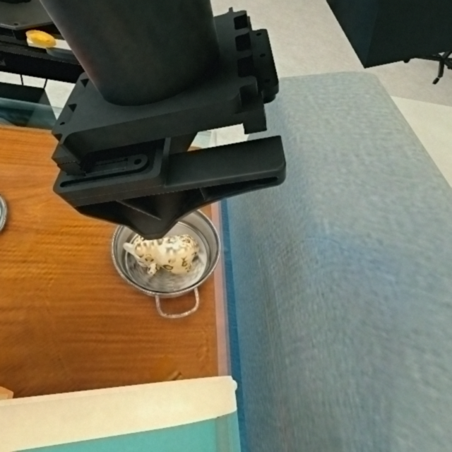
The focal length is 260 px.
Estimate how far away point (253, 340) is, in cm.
36.8
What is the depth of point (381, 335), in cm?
19.3
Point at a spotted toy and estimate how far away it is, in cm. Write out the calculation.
Location: (186, 247)
Edges: (133, 256), (196, 253)
Apparent size = √((196 − 133)² + (256 − 253)²) = 63 px
Real size ≈ 5.9 cm
Distance from the camera = focal length × real size / apparent size = 260 × 5.9 / 63 = 24.3 cm
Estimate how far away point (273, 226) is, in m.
0.338
